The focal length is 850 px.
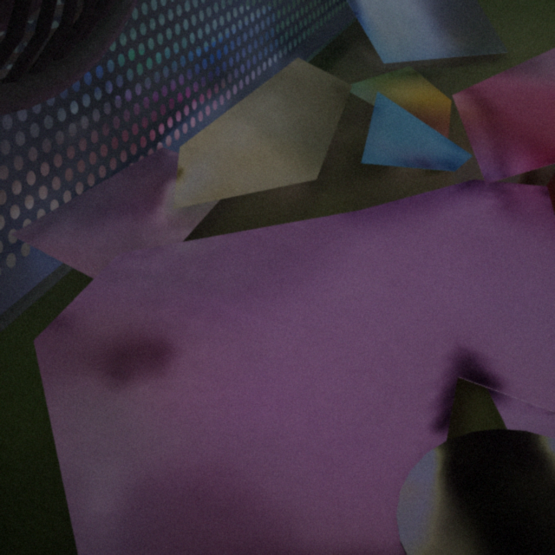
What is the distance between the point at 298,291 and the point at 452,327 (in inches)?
2.19

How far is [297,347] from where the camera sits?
274 millimetres

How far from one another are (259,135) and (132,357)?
21.1 cm

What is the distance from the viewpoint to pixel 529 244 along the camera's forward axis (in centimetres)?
35.4

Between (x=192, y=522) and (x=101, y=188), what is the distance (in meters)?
0.252

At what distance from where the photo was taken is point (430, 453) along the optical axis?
22.8 cm

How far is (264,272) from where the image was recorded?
317 mm

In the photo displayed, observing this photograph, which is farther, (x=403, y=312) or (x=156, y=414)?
(x=403, y=312)

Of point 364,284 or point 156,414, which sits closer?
point 156,414

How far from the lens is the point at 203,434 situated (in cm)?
23.7

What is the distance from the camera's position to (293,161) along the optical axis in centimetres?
43.5

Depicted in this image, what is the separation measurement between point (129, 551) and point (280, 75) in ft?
1.178

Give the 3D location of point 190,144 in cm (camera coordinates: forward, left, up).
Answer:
(43.4, 4.4, 6.8)

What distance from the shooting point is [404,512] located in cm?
21.1

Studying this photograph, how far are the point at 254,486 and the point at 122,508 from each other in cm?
3.4

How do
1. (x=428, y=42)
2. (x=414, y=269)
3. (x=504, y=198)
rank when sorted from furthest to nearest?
(x=428, y=42), (x=504, y=198), (x=414, y=269)

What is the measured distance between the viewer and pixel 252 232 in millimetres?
347

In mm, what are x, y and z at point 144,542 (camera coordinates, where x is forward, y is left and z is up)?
(204, 32, -64)

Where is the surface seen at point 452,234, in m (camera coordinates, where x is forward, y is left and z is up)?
(0.356, -0.073, 0.018)

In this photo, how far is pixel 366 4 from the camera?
2.286 feet

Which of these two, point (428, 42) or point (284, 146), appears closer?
point (284, 146)

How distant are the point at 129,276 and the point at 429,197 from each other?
0.150 m

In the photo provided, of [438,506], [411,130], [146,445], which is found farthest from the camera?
[411,130]
